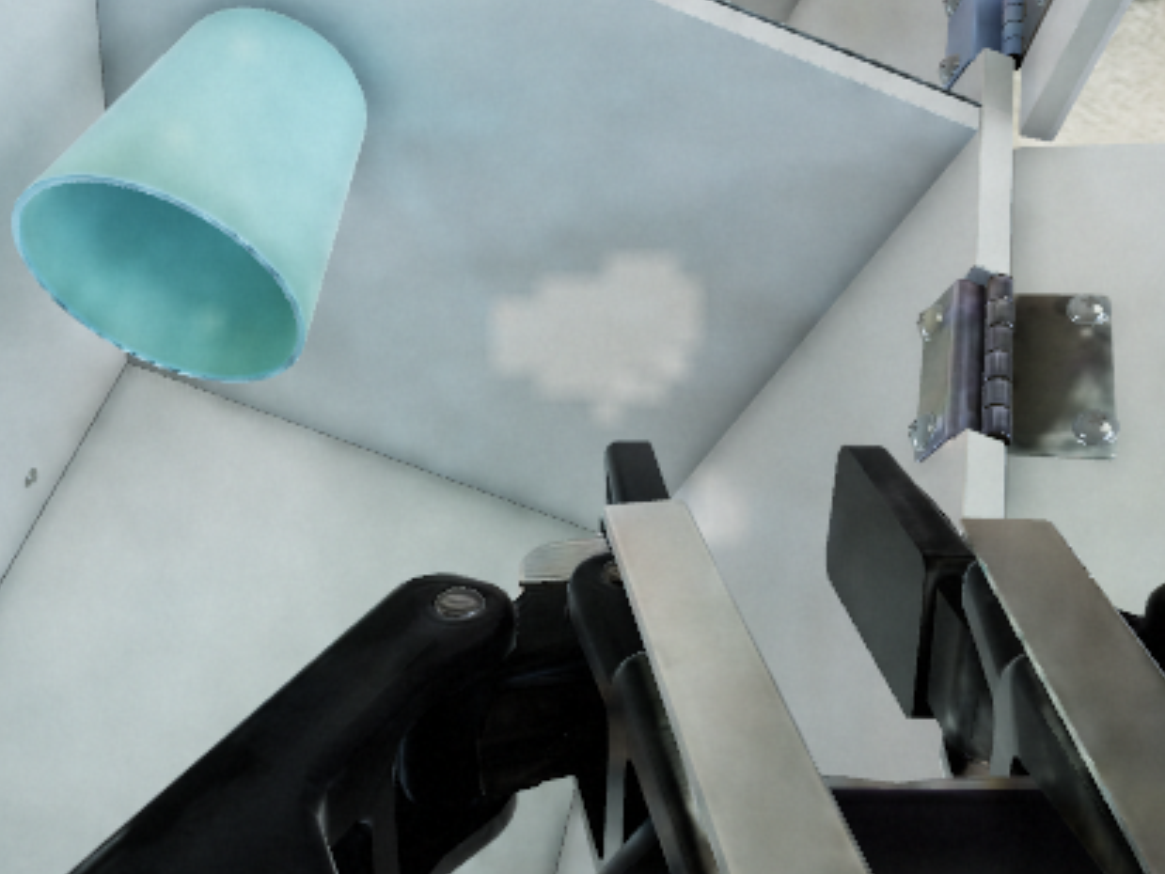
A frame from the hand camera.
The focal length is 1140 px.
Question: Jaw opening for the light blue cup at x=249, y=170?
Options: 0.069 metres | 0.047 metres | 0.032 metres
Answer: 0.069 metres

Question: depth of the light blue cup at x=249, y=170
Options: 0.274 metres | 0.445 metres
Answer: 0.274 metres

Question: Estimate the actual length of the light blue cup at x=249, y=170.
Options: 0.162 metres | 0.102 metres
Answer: 0.102 metres

